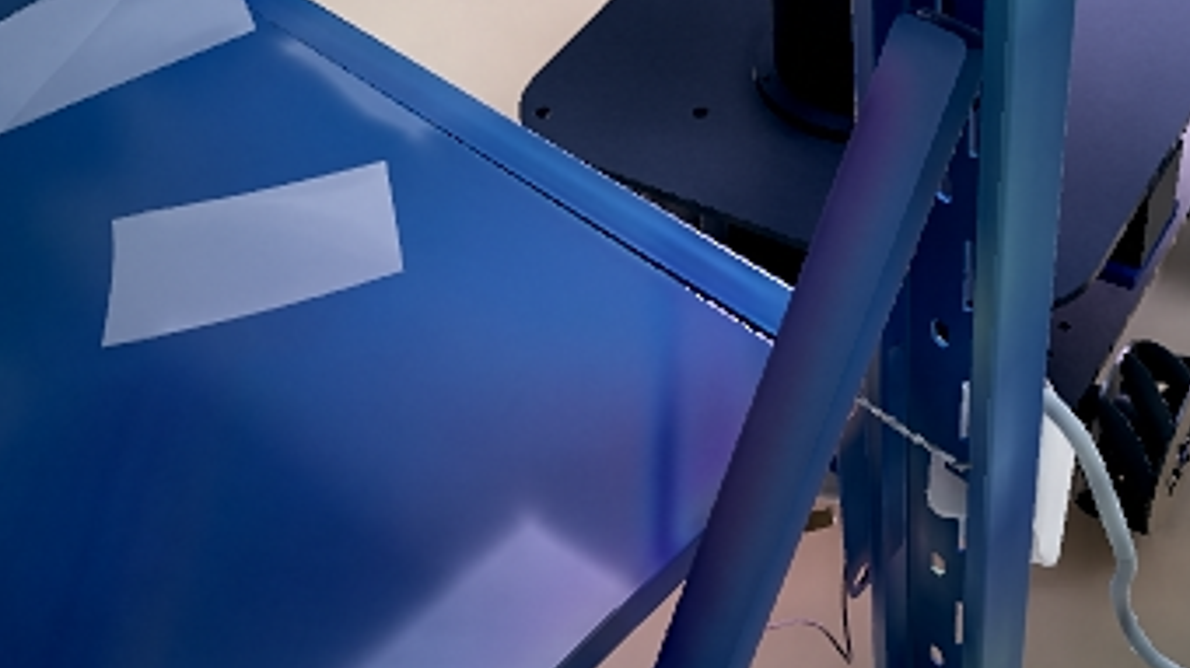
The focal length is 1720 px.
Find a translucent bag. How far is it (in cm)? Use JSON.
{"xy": [190, 292], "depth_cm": 57.3}
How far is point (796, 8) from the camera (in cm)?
124.5
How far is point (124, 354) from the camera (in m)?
0.559
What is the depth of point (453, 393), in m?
0.537
